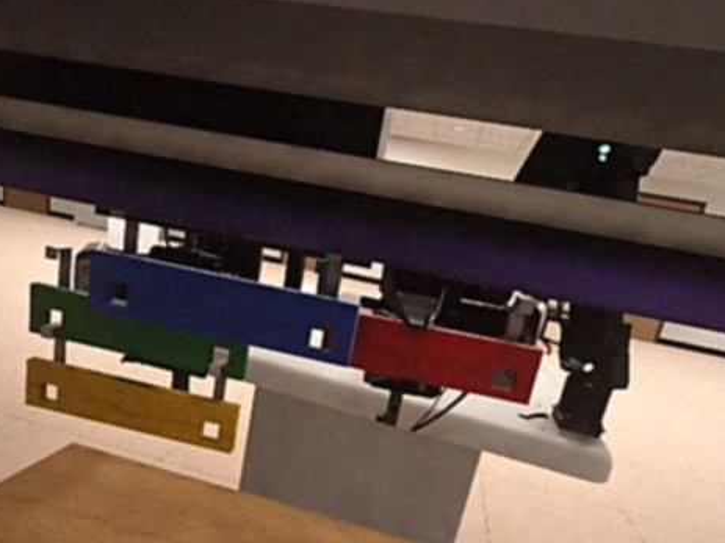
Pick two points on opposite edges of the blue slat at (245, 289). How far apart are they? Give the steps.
Physical span ≈ 15.9 cm
Endpoints: (91, 255), (358, 315)
Span in the image = √((358 - 91)² + (315 - 255)²) = 274 px
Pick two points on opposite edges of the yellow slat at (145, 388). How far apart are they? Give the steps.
Physical span ≈ 16.0 cm
Endpoints: (26, 362), (239, 409)
Span in the image = √((239 - 26)² + (409 - 362)²) = 218 px
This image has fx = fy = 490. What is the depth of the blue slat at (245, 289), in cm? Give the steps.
Distance from the camera = focal length × physical span / span in the image = 490 × 15.9 / 274 = 28.4 cm
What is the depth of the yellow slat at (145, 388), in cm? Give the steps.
Distance from the camera = focal length × physical span / span in the image = 490 × 16.0 / 218 = 36.0 cm
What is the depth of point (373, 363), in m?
0.315
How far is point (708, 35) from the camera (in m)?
0.123
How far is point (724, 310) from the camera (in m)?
0.146
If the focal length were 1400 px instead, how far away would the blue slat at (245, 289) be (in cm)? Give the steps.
Distance from the camera = focal length × physical span / span in the image = 1400 × 15.9 / 274 = 81.2 cm
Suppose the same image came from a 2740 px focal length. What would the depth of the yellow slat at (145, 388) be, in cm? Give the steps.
Distance from the camera = focal length × physical span / span in the image = 2740 × 16.0 / 218 = 201.1 cm
